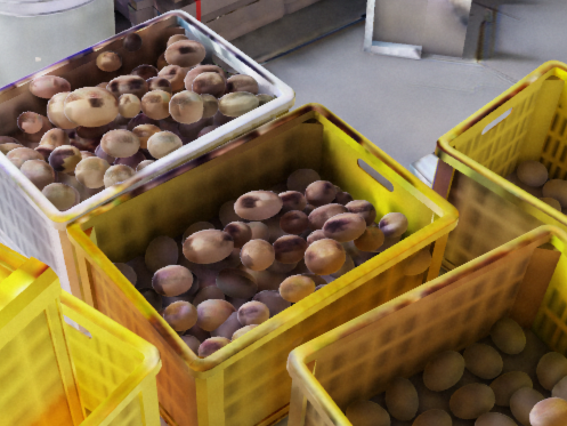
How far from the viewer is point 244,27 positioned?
2184 millimetres

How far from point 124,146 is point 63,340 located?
0.430 m

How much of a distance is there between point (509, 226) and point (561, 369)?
24.2 cm

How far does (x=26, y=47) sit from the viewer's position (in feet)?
6.044

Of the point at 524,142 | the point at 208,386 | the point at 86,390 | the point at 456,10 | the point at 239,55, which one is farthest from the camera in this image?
the point at 456,10

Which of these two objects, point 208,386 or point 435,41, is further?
point 435,41

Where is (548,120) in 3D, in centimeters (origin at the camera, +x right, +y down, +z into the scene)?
(49.3, -17.2, 178.5)

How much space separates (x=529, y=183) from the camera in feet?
6.005

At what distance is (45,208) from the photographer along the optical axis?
1.390 meters

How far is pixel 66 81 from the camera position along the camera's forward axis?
5.361 feet

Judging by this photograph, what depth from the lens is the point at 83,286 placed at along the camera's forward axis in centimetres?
146.8

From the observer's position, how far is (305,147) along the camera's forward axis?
5.337ft

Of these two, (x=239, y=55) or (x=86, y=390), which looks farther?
(x=239, y=55)

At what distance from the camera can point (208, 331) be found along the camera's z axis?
1.412m

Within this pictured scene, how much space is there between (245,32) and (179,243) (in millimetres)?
812

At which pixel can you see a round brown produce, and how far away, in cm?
[334,255], 137.9 cm

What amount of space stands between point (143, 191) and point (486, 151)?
645 mm

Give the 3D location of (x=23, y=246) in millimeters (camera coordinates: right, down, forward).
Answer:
(-460, 58, 1639)
